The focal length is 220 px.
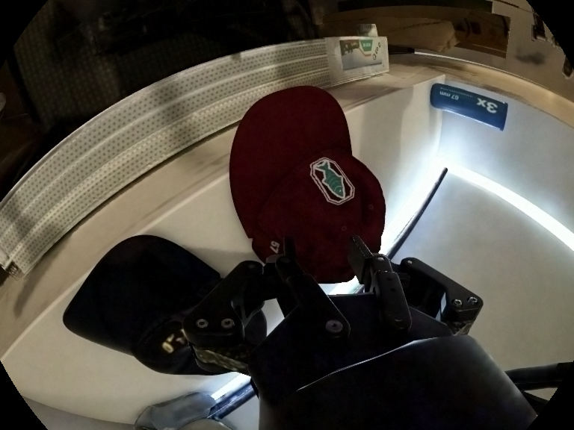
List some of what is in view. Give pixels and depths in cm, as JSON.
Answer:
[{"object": "blue cylinder", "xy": [442, 99], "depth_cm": 41.3}, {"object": "light blue cap", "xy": [150, 417], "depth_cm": 24.5}]

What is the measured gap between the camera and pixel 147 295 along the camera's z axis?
0.151m

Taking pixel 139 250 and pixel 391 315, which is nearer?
pixel 391 315

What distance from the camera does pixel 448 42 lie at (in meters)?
0.524

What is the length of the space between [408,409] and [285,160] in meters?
0.211

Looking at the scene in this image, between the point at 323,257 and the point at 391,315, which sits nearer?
the point at 391,315

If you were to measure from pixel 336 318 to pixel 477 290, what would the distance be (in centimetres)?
56.5

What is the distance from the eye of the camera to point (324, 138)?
23.6 cm

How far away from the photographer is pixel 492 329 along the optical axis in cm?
30.4

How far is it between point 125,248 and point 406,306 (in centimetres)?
18.4

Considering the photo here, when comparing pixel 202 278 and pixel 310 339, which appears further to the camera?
pixel 202 278

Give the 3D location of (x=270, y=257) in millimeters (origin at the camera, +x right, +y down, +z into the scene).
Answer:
(-10, 26, 137)

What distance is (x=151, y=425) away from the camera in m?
0.249

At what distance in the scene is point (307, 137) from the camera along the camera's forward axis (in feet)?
0.724

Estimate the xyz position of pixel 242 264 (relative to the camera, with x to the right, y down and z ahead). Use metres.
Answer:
(-0.024, 0.027, 0.116)

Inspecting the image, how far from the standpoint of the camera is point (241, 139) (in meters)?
0.189

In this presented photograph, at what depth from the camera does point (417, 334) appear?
0.065m

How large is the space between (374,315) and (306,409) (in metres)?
0.057
